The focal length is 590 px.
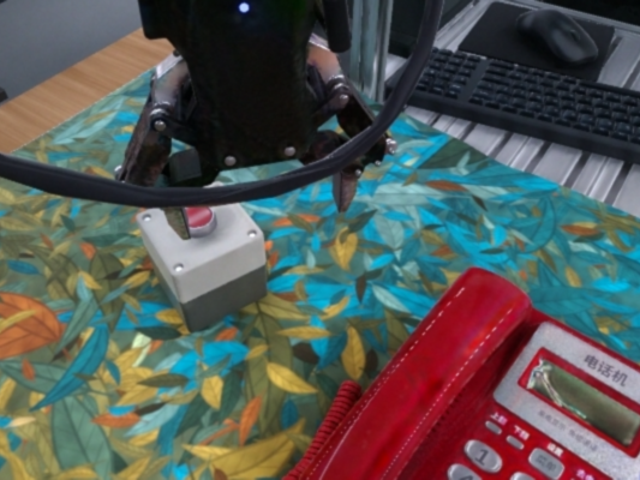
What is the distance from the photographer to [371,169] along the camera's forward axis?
0.61 meters

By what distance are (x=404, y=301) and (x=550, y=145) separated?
274 mm

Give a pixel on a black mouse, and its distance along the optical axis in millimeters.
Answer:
(557,45), 735 millimeters

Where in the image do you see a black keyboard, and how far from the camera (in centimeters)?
(480,83), 68.4 centimeters

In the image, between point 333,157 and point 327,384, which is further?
point 327,384

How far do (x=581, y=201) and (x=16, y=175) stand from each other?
55.9 cm

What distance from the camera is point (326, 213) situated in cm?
56.6

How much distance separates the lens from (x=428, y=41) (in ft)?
0.65

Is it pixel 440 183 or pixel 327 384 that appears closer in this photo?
pixel 327 384

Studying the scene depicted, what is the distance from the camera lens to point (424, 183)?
1.955ft

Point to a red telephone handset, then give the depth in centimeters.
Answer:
[470,299], 38.7 centimeters

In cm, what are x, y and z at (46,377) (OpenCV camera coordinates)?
(-21.0, 10.6, 44.2)

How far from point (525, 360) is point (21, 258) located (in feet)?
1.42

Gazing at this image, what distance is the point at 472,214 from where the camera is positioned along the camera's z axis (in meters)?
0.57

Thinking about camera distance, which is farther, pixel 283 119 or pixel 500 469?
pixel 500 469

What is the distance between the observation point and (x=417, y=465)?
360 mm

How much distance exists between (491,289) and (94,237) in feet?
1.18

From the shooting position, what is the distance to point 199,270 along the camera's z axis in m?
0.42

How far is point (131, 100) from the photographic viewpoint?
0.70m

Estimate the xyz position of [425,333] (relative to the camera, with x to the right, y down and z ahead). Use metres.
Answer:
(0.066, 0.058, 0.371)
